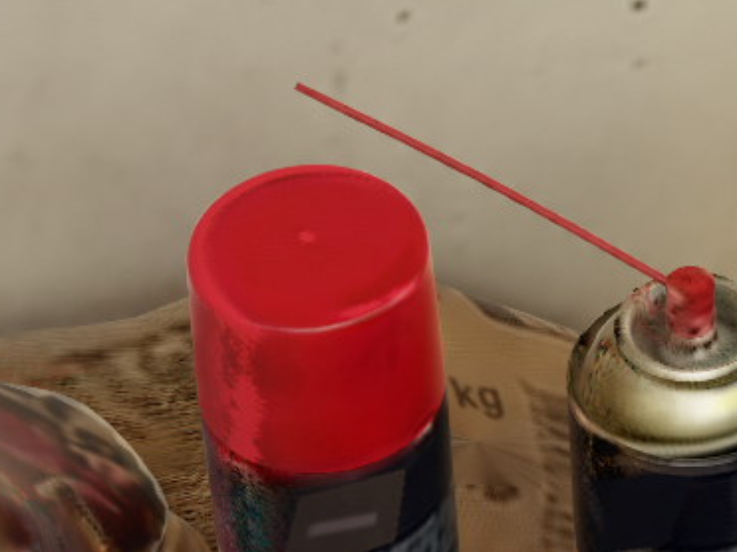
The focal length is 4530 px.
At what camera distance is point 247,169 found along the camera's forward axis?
133.9 cm

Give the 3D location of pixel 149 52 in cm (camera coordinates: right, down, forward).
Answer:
(-6.3, -6.4, 130.0)

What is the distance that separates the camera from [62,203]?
52.55 inches

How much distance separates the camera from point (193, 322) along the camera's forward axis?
952 mm

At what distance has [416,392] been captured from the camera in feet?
3.13

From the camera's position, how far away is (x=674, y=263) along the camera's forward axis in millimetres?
1399

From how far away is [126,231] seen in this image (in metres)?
1.35

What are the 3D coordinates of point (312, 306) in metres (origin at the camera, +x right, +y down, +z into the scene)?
(-0.011, 0.006, 0.933)

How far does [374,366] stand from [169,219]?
1.355 feet

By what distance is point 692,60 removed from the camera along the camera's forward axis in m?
1.34

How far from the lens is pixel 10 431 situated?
1199 millimetres

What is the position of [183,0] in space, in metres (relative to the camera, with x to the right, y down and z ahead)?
(-0.052, -0.078, 1.289)

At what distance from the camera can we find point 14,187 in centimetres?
132.7
